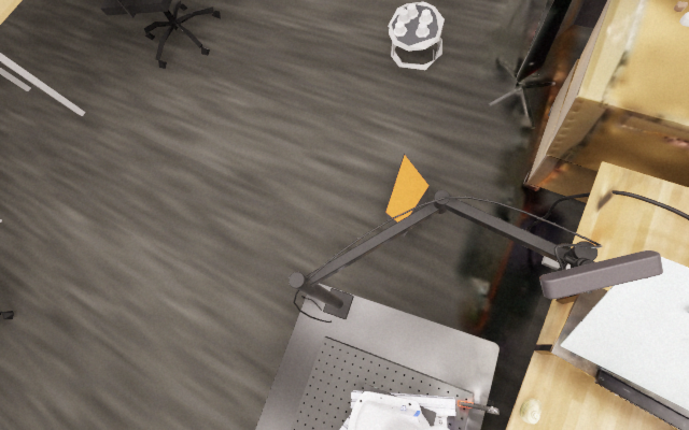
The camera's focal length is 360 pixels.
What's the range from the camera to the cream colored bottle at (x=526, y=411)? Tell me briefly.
Estimated at 36.5 inches.
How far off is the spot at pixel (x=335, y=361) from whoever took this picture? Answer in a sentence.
I'd say 43.2 inches.
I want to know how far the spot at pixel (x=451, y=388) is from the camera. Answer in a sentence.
The camera is 39.8 inches from the spot at pixel (x=451, y=388).
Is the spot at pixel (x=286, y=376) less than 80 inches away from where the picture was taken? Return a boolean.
true
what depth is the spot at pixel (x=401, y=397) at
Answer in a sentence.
The depth is 38.7 inches.
